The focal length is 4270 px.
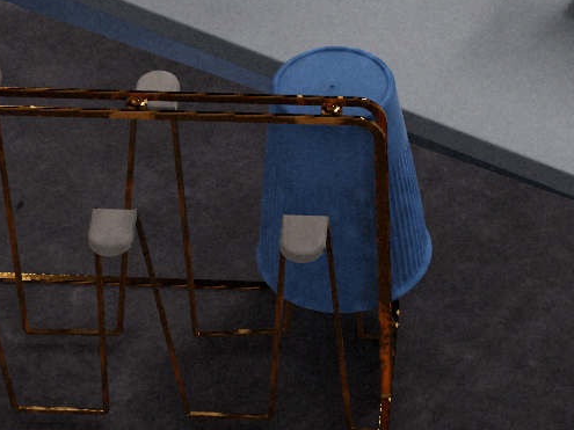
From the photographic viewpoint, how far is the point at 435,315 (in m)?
2.104

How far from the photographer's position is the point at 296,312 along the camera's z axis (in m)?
2.109

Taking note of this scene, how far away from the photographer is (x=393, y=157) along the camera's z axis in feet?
6.587

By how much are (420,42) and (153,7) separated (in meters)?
0.146

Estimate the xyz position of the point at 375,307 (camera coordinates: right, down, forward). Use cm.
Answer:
(4.2, 4.4, 204.5)

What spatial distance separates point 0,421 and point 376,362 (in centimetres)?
18.5

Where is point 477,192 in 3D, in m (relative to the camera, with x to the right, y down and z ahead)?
(0.096, -0.011, 2.164)

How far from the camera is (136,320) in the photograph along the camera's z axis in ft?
6.919

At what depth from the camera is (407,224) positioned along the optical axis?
6.678 ft

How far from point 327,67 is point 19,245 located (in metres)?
0.223

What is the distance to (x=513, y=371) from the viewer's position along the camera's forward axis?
2.075m

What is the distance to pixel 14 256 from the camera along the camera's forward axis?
6.780 ft

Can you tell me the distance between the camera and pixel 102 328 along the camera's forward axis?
79.27 inches

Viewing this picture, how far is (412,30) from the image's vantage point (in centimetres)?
226.1

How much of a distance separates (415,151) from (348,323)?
0.127 meters

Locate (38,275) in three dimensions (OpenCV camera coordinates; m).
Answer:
(-0.124, 0.030, 2.131)
